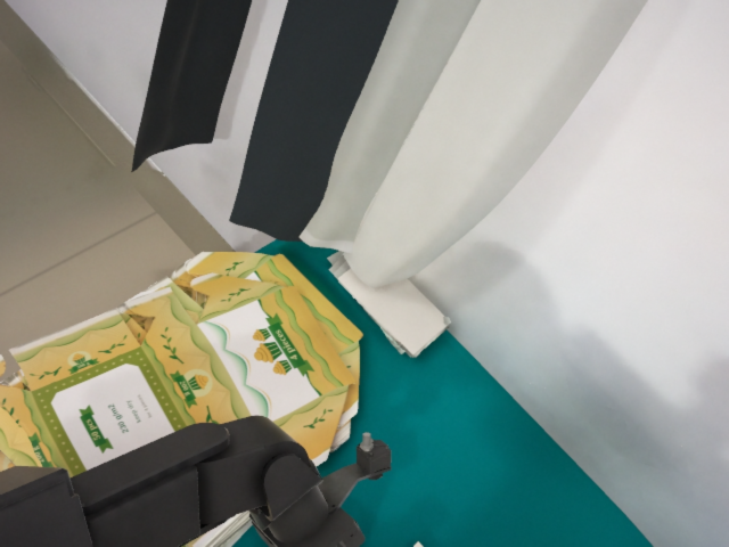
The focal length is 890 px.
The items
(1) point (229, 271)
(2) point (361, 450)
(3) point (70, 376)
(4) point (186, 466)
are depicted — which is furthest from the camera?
(1) point (229, 271)

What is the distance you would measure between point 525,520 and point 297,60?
0.573 metres

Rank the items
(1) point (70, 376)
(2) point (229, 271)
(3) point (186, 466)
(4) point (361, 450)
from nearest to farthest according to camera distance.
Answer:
1. (3) point (186, 466)
2. (4) point (361, 450)
3. (1) point (70, 376)
4. (2) point (229, 271)

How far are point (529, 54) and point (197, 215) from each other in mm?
790

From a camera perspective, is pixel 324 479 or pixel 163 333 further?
pixel 163 333

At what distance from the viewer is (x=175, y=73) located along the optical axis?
1.060m

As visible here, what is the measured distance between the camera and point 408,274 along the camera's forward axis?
3.560 feet

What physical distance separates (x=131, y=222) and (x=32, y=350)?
58.5 centimetres

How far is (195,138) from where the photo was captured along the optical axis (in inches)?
46.81

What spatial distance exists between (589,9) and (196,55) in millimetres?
526

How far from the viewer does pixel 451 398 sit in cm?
108.3

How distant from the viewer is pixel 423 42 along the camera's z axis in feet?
2.710

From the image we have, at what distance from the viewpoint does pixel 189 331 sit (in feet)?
3.223

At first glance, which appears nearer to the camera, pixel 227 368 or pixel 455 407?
pixel 227 368

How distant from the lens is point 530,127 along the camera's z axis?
0.804 meters

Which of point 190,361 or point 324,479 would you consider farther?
point 190,361

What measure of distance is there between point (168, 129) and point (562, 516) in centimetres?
67.9

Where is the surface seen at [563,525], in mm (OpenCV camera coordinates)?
(231, 294, 1037)

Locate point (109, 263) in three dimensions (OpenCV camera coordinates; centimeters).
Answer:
(-40.9, -1.6, 143.3)

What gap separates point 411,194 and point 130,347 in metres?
0.340

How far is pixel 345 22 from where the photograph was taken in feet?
2.813

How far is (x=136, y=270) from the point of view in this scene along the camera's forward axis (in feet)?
4.731

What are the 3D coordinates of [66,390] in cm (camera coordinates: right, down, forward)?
(-30.2, 11.8, 90.4)
